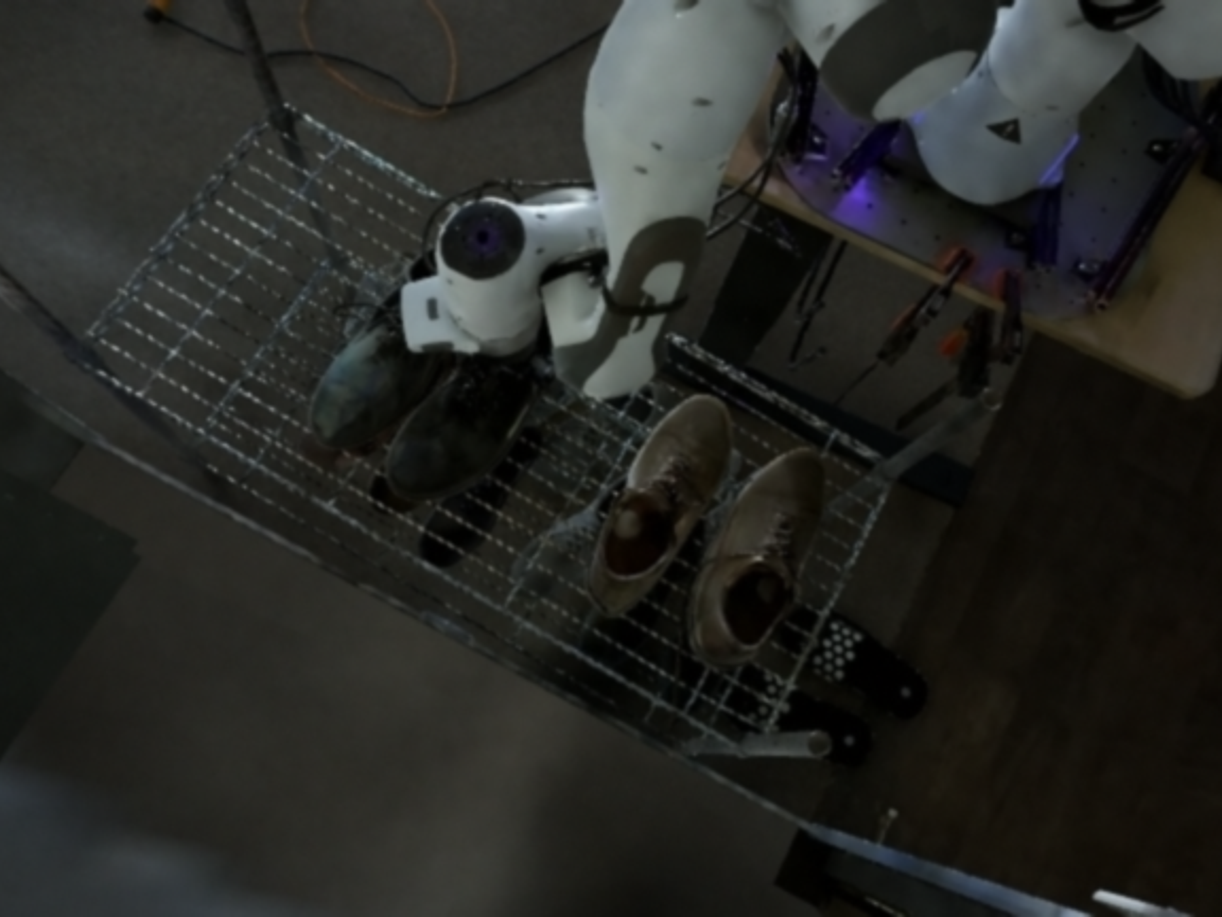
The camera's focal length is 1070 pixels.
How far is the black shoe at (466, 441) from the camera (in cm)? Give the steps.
Real span ≈ 11.2 cm
Endpoints: (422, 403), (495, 466)
Span in pixels = √((495 - 422)² + (466 - 403)²) = 96 px
Depth = focal length × real span / span in pixels = 1070 × 11.2 / 96 = 124.8 cm
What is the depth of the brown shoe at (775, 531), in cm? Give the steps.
Real span ≈ 28.3 cm
Endpoints: (705, 663), (818, 452)
Span in pixels = √((818 - 705)² + (663 - 452)²) = 239 px
Depth = focal length × real span / span in pixels = 1070 × 28.3 / 239 = 126.7 cm
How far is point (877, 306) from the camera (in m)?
2.04
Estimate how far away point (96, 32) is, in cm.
193.0
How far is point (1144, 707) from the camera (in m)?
1.93
